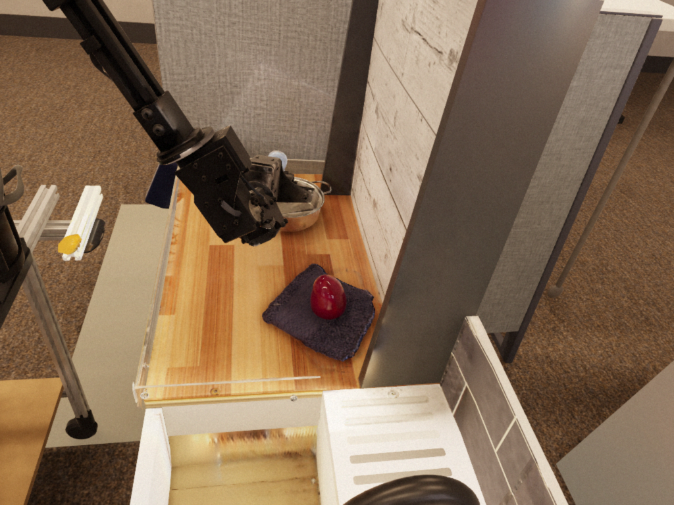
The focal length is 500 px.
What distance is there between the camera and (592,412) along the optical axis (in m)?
1.129

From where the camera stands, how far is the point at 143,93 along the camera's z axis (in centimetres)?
35.9

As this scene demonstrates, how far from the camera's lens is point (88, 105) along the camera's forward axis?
202.1cm

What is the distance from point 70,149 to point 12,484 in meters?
1.326

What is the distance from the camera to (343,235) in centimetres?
66.7

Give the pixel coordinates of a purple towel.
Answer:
[361,310]

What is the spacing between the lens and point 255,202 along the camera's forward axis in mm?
430

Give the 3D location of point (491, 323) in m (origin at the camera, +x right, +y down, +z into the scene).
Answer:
(0.344, 0.159, 1.119)

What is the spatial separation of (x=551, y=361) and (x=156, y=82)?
1.155 metres

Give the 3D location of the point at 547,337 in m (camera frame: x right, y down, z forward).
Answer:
(0.541, 0.219, 1.294)

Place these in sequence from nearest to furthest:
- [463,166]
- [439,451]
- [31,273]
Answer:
1. [463,166]
2. [439,451]
3. [31,273]

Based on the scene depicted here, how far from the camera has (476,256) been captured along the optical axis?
39.1 centimetres

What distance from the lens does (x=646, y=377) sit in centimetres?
122.6

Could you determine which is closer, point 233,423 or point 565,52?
point 565,52

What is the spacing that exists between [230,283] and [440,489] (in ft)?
1.197

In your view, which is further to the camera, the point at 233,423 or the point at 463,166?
the point at 233,423

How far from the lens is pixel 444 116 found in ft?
1.033

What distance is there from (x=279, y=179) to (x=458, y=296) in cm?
22.7
